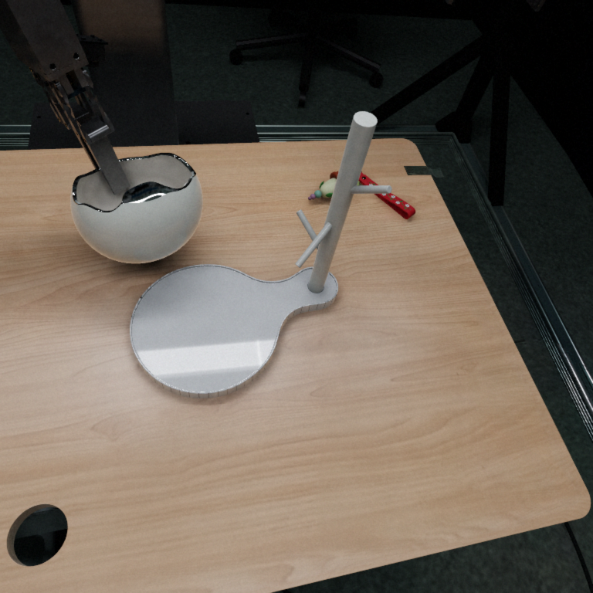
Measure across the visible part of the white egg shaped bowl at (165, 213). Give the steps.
Physical span ≈ 13.2 cm
Edges: (73, 219), (202, 200)
Span in the image = √((202 - 73)² + (219 - 200)²) = 130 px
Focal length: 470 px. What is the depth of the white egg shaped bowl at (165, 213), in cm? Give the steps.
Distance = focal length · physical span / span in the image = 470 · 13.2 / 130 = 47.7 cm
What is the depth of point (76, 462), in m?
0.451
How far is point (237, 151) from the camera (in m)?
0.721
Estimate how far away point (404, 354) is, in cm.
56.2
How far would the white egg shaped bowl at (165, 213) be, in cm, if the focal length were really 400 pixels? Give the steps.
Distance = focal length · physical span / span in the image = 400 · 13.2 / 130 = 40.6 cm
